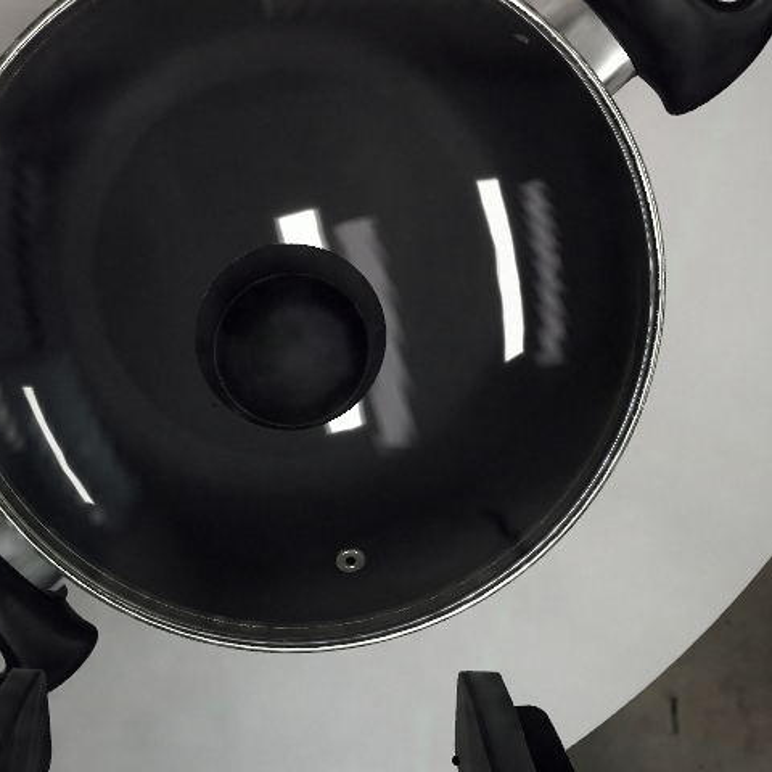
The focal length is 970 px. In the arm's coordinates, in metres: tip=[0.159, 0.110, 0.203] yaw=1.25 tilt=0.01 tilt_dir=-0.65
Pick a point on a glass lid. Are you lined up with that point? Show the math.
Glass lid: at (129, 361)
Where the gripper would land: (268, 444)
Error right in the image: about -0.044 m
Error up in the image: about 0.028 m
Image right, in the arm's axes = (cos(yaw), sin(yaw)) = (cos(1.25), sin(1.25)) = (0.315, 0.949)
Image up, in the arm's axes = (-sin(yaw), cos(yaw)) = (-0.949, 0.315)
Move = error right * image right + error up * image up = -0.044 * (0.315, 0.949) + 0.028 * (-0.949, 0.315) = (-0.040, -0.033) m
New position = tip + move = (0.159, 0.110) + (-0.040, -0.033) = (0.119, 0.077) m
Length of the move = sqrt((-0.040)^2 + (-0.033)^2) = 0.052 m
Lined up (within 0.02 m)? 0.052 >= 0.02, so no
